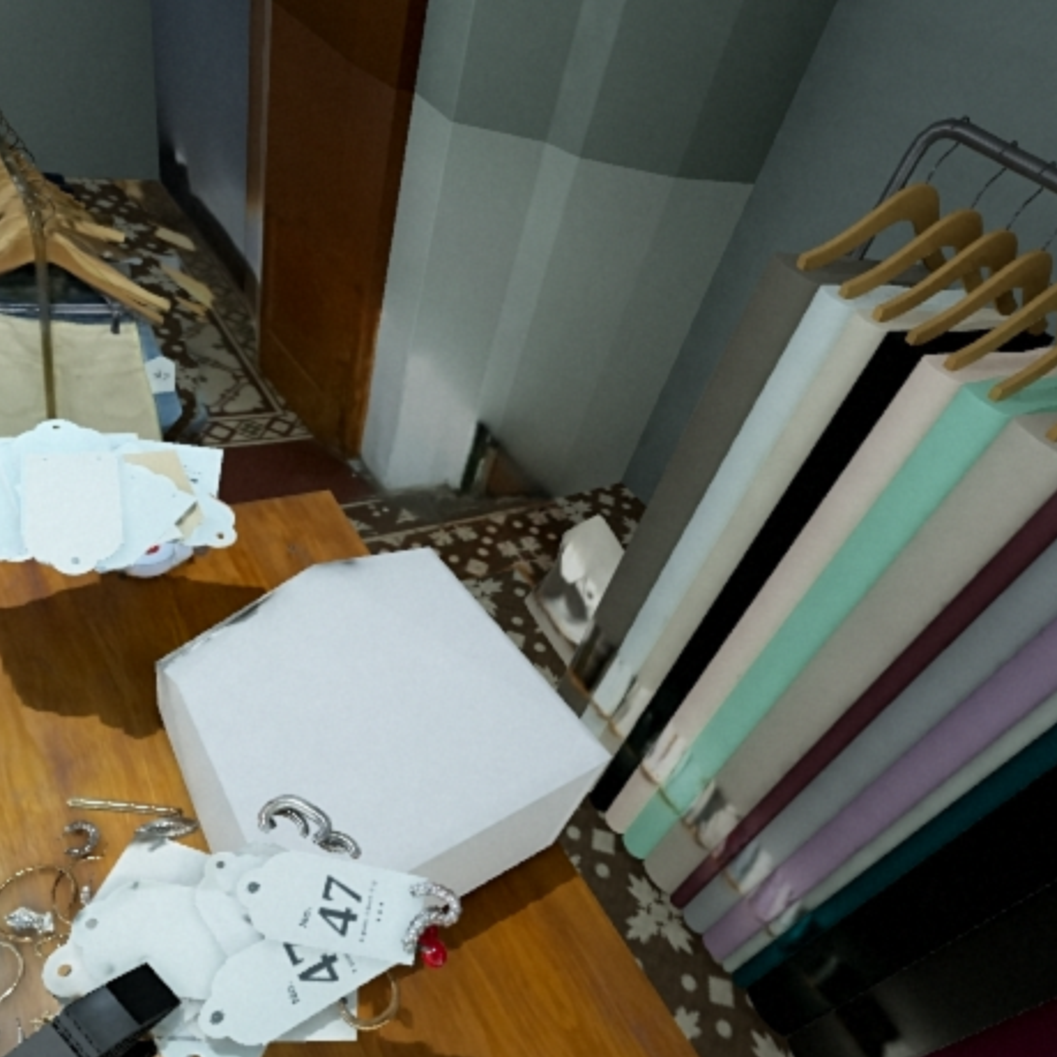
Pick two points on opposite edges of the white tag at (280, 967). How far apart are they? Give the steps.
Physical size ≈ 4.5 cm
Endpoints: (263, 939), (310, 1016)
Apparent size = √((310 − 263)² + (1016 − 939)²) = 90 px
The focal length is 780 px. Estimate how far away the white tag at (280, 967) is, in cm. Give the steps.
Distance from the camera = focal length × physical size ÷ apparent size = 780 × 4.5 ÷ 90 = 39.0 cm
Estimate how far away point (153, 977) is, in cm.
36.9
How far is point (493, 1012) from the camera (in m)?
0.63
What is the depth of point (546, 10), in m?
1.74
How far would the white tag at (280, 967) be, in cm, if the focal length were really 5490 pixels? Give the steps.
Distance from the camera = focal length × physical size ÷ apparent size = 5490 × 4.5 ÷ 90 = 274.5 cm
